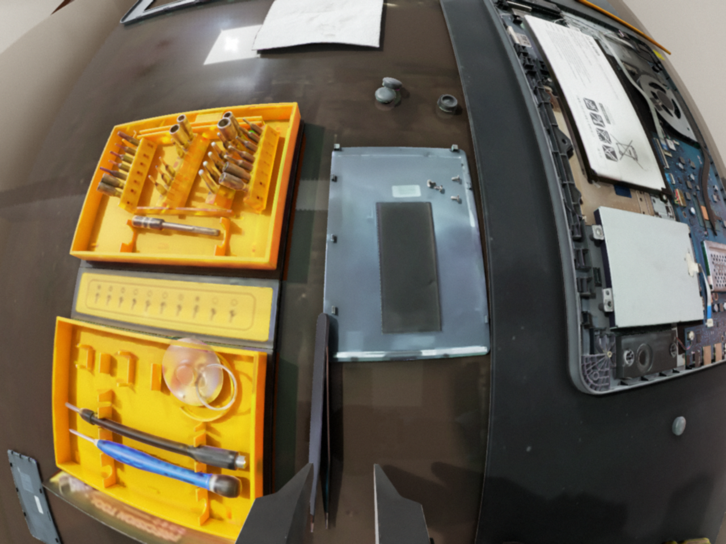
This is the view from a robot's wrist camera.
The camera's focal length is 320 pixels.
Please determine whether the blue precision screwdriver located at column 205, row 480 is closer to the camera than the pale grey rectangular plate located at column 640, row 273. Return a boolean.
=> True
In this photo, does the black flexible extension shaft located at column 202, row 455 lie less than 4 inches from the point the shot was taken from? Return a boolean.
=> False
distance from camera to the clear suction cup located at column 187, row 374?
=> Approx. 5.2 inches.
